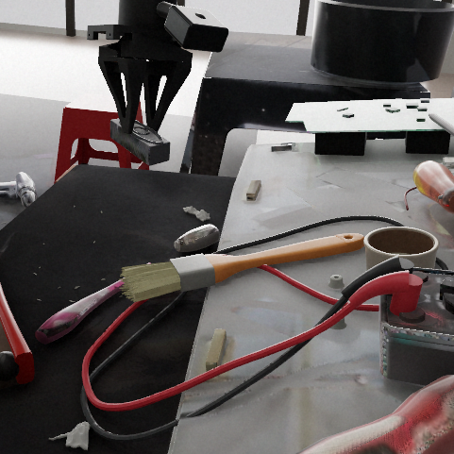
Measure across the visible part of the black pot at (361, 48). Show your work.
Physical span ≈ 29.6 cm
Edges: (312, 34), (449, 44)
Apparent span = √((449 - 312)² + (44 - 34)²) = 137 px
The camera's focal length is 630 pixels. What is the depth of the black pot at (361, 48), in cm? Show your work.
Distance from the camera = focal length × physical span / apparent span = 630 × 29.6 / 137 = 136.1 cm
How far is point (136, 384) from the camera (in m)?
0.372
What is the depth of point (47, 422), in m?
0.341
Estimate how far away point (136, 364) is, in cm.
38.8
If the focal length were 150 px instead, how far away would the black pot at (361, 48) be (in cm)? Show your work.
Distance from the camera = focal length × physical span / apparent span = 150 × 29.6 / 137 = 32.4 cm
